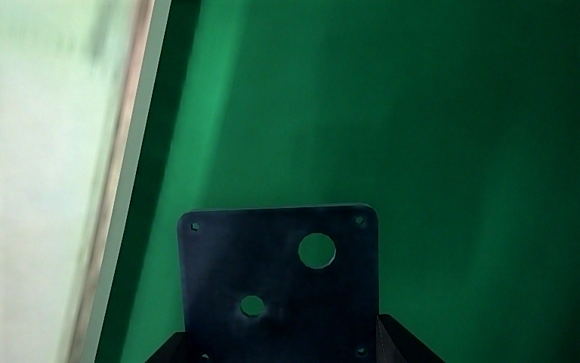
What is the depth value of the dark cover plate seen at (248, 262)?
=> 10.5 centimetres
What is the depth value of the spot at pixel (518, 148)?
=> 14.9 centimetres
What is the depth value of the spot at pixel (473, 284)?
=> 15.6 centimetres
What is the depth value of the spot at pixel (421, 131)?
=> 14.7 centimetres
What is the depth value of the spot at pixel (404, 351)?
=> 8.5 centimetres
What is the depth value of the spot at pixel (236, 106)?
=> 14.3 centimetres
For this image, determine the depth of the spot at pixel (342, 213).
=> 10.3 centimetres
